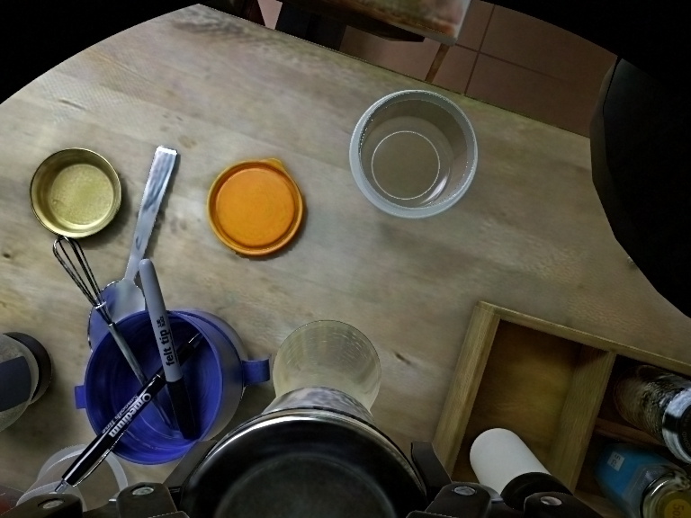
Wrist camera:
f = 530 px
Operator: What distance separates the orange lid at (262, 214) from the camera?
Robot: 44.9 centimetres
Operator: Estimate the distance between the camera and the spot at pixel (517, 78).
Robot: 135.4 centimetres
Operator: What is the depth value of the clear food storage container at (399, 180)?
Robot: 45.1 centimetres
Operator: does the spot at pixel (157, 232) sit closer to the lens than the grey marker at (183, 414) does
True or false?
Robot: false
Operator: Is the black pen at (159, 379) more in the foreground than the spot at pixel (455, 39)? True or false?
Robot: true
